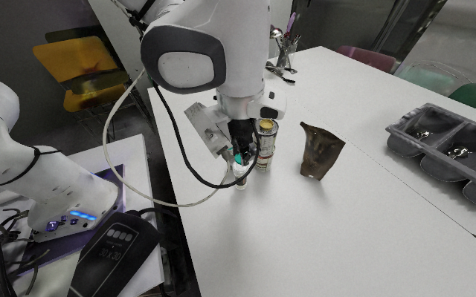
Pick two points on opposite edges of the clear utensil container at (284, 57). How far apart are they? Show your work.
Real span ≈ 13.0 cm
Edges: (275, 52), (294, 55)
Apparent span = √((294 - 275)² + (55 - 52)²) = 19 px
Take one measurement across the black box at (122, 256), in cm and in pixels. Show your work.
Real span ≈ 14.6 cm
Edges: (94, 234), (138, 269)
Apparent span = √((138 - 94)² + (269 - 234)²) = 56 px
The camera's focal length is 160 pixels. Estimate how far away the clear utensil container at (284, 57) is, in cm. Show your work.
Distance = focal length · real span / apparent span = 160 · 13.0 / 19 = 109.5 cm
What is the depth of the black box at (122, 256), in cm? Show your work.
Distance = focal length · real span / apparent span = 160 · 14.6 / 56 = 41.7 cm
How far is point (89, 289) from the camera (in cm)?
33.9
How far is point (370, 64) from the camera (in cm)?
127.6
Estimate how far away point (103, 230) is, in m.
0.414
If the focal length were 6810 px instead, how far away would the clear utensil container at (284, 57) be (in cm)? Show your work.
Distance = focal length · real span / apparent span = 6810 · 13.0 / 19 = 4659.5 cm
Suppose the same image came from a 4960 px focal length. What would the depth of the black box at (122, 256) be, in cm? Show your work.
Distance = focal length · real span / apparent span = 4960 · 14.6 / 56 = 1293.1 cm
